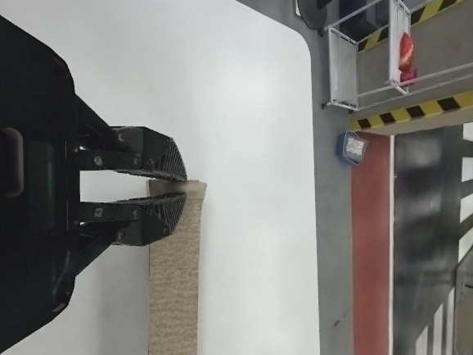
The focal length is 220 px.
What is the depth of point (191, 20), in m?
0.27
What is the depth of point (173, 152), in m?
0.16
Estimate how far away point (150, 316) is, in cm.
20.7
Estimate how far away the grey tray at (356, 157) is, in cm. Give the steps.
Real size: about 20.0 cm
Edges: (351, 160), (358, 137)
Apparent size = sqrt((358 - 351)^2 + (160 - 137)^2) = 24 px
Distance = focal length * real size / apparent size = 220 * 20.0 / 24 = 183.3 cm
